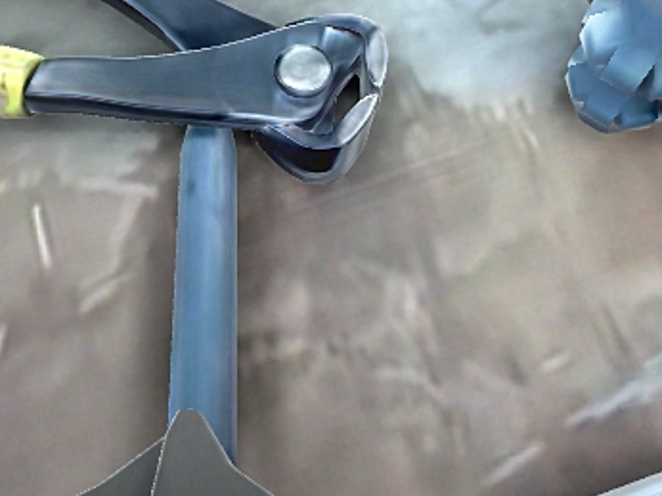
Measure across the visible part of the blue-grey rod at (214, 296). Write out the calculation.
Real size ≈ 1.0 cm
Opposite edges: (174, 296), (237, 296)
Size in the image = 237 − 174 = 63 px
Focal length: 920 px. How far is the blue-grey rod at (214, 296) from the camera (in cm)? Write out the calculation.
Distance = focal length × real size ÷ size in the image = 920 × 1.0 ÷ 63 = 14.6 cm
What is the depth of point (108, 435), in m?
0.152
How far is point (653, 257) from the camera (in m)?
0.165
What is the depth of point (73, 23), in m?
0.187
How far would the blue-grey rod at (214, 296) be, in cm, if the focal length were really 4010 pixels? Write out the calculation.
Distance = focal length × real size ÷ size in the image = 4010 × 1.0 ÷ 63 = 63.7 cm
